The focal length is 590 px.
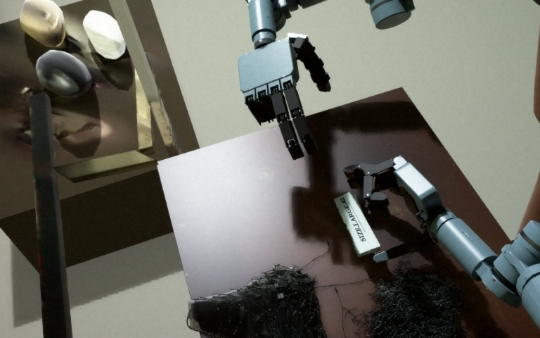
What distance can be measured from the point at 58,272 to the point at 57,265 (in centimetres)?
1.5

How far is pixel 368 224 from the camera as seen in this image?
1.069 meters

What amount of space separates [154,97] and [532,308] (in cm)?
76.4

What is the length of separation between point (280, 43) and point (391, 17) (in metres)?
0.236

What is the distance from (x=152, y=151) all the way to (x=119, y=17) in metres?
0.357

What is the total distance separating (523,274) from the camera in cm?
74.2

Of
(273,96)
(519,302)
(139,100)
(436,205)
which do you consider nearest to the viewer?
(519,302)

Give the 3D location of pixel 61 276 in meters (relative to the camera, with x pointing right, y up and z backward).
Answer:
(-0.389, -0.200, -1.100)

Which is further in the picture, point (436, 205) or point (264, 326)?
point (264, 326)

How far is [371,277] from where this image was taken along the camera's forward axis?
103.1 centimetres

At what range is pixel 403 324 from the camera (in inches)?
37.30

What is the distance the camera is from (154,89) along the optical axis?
1136 millimetres

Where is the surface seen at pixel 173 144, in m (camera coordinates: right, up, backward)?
(-0.206, 0.053, -1.255)

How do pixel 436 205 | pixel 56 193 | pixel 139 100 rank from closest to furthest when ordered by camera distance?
pixel 436 205, pixel 56 193, pixel 139 100

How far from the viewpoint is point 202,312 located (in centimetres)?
102.4

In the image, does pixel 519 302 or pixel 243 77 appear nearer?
pixel 519 302

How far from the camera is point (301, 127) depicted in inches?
40.46

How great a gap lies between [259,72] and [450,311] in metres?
0.527

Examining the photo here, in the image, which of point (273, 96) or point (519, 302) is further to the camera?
point (273, 96)

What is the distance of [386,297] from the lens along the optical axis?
0.988m

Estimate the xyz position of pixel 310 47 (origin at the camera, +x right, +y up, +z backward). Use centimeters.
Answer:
(7.4, 22.2, -108.1)

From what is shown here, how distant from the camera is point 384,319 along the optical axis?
96.0cm

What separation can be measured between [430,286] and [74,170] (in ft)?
2.503
